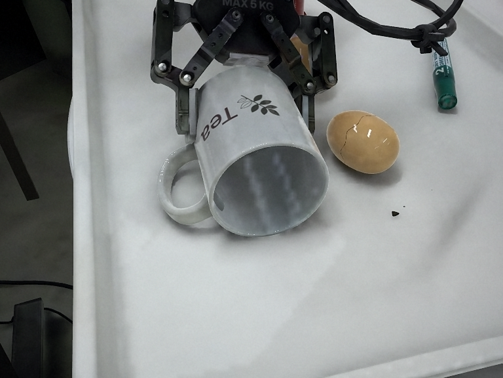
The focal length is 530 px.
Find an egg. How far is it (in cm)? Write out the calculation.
Location: (345, 123)
Edge pixels: (332, 151), (358, 110)
Span in the image = √((358 − 332)² + (151 − 110)²) = 49 px
Actual span ≈ 3.8 cm
Distance from the camera = focal length × actual span ÷ span in the image = 530 × 3.8 ÷ 49 = 41.1 cm
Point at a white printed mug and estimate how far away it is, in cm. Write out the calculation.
Location: (267, 170)
Edge pixels: (221, 225), (288, 89)
Span in the image = √((288 − 221)² + (225 − 89)²) = 152 px
Actual span ≈ 11.0 cm
Distance from the camera = focal length × actual span ÷ span in the image = 530 × 11.0 ÷ 152 = 38.4 cm
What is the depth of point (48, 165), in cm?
160.0
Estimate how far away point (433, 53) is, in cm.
55.8
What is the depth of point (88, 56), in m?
0.535
